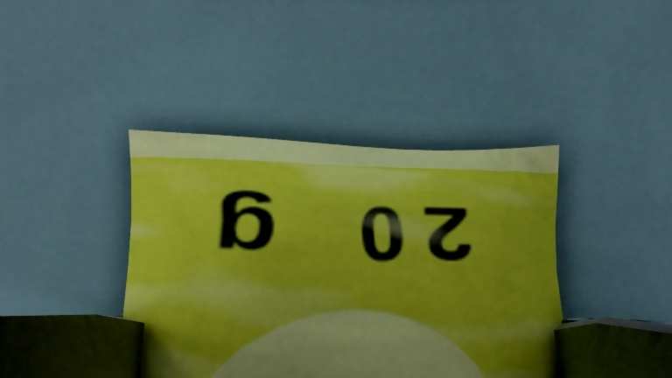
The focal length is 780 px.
point (526, 112) distance to camera = 5.0 in.
point (469, 272) depth (from camera) = 4.1 in.
lens-to-point (416, 43) distance = 5.1 in.
